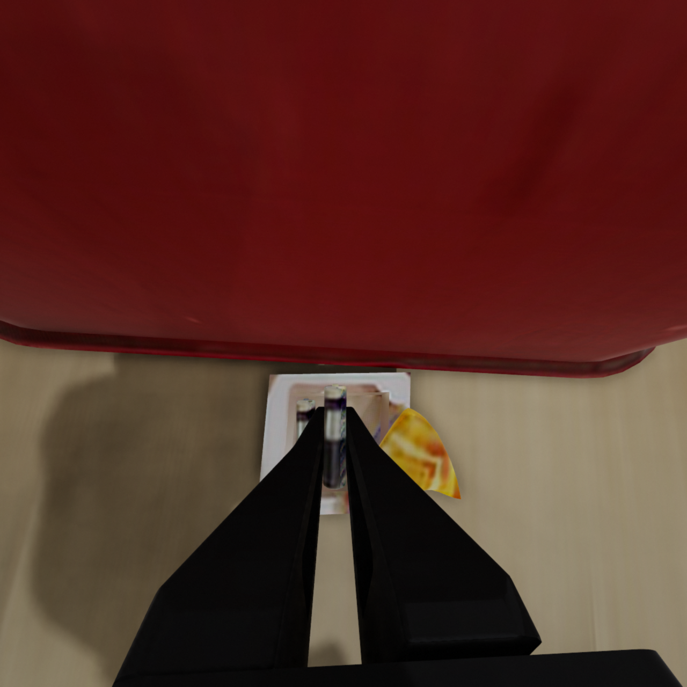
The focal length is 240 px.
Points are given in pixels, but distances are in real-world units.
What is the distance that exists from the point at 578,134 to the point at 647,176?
0.01 meters

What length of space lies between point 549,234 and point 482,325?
51mm

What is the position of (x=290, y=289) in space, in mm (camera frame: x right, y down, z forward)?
(-17, -17, 73)

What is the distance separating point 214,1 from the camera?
26 millimetres

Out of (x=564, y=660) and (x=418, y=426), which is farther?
(x=418, y=426)

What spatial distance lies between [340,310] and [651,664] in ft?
0.28

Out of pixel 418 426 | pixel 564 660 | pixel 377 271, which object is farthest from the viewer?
pixel 418 426

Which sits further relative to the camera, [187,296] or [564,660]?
[187,296]

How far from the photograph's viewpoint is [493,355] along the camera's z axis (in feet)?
0.43

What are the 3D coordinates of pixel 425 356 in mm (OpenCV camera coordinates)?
(47, 8, 135)

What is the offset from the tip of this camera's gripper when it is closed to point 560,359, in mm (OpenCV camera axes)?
(127, -25, 24)

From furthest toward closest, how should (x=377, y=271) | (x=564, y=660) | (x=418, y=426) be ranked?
(x=418, y=426), (x=377, y=271), (x=564, y=660)

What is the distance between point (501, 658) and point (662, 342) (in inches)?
5.84

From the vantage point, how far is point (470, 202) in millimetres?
41

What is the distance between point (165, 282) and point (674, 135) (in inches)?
4.30

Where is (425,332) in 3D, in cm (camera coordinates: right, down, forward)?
(3.6, -0.5, 10.3)

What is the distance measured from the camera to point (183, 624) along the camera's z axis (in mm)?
31

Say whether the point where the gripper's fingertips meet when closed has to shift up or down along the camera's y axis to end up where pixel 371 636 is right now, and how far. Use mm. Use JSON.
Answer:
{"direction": "down", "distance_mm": 31}

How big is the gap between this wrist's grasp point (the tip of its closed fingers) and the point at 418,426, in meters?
0.04

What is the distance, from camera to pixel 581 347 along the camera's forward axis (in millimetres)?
112

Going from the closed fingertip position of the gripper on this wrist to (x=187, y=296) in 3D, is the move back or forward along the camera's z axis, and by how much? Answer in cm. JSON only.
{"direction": "back", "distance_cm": 2.9}

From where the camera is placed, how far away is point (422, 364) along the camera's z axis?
0.14 m

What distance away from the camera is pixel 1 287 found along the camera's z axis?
0.264 ft

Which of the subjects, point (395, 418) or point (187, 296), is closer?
point (187, 296)

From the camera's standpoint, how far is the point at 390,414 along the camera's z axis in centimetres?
12.9

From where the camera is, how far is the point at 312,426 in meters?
0.09
